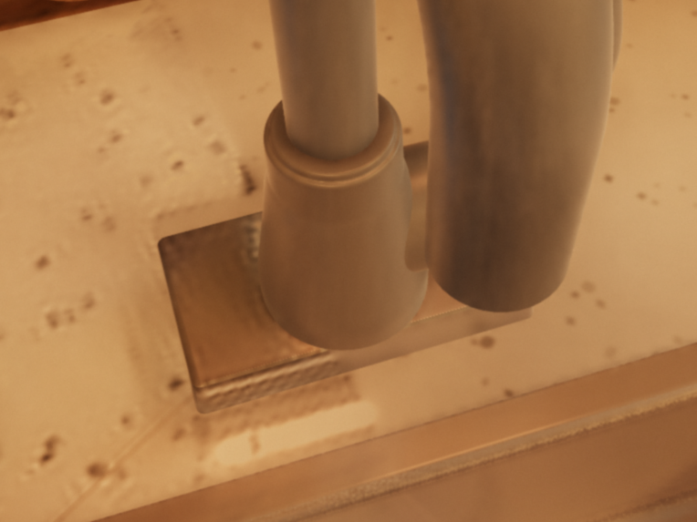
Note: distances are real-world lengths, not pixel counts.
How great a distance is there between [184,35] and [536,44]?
0.830ft

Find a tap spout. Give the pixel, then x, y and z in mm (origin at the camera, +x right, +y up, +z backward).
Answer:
(530, 188), at (19, 8, -105)

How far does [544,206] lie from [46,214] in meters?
0.215

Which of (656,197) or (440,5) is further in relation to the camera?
(656,197)

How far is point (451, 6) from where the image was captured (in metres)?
0.094

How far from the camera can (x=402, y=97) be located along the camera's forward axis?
0.313 metres

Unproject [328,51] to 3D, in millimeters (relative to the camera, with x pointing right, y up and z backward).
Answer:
(-3, 37, -180)

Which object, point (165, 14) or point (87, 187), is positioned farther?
point (165, 14)

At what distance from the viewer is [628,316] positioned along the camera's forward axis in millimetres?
269

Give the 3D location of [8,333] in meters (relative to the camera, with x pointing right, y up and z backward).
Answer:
(-0.090, -0.019, -0.274)

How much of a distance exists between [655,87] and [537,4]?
236 mm

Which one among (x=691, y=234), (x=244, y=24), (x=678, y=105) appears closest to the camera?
(x=691, y=234)

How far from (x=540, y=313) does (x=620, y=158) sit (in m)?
0.060

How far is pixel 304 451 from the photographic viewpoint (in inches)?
9.94

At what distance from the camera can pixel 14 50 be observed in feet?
1.082

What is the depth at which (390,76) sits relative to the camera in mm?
318

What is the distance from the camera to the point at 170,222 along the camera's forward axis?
0.956 feet

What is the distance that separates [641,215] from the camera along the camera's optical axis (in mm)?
286
